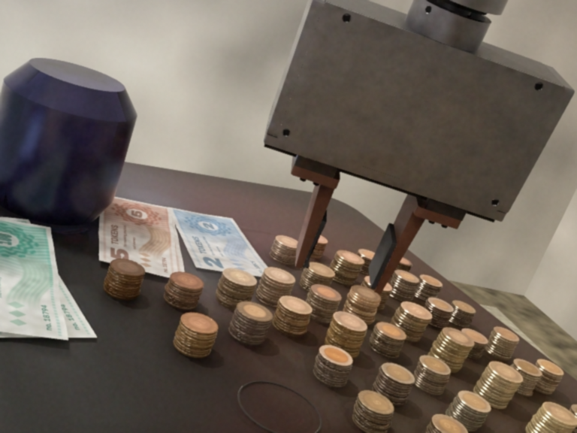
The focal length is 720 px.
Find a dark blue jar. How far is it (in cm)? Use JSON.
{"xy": [61, 174], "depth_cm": 58.3}
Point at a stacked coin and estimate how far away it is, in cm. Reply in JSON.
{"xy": [194, 281], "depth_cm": 55.5}
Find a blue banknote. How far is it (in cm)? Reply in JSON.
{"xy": [233, 246], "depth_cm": 69.7}
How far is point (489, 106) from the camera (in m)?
0.379
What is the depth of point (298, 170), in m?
0.405
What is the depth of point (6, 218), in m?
0.585
